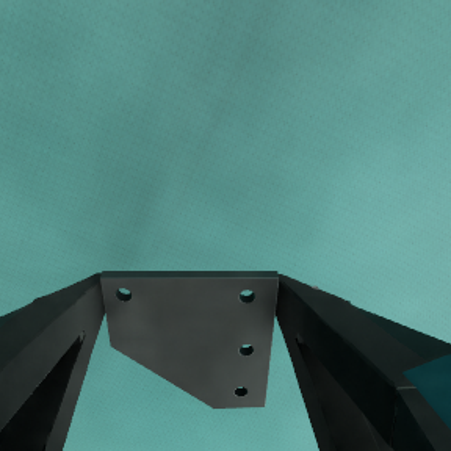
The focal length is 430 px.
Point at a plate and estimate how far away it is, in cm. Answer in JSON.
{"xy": [162, 313], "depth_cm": 13.3}
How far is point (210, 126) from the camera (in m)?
0.168
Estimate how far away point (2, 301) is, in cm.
21.0
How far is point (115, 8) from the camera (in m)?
0.148
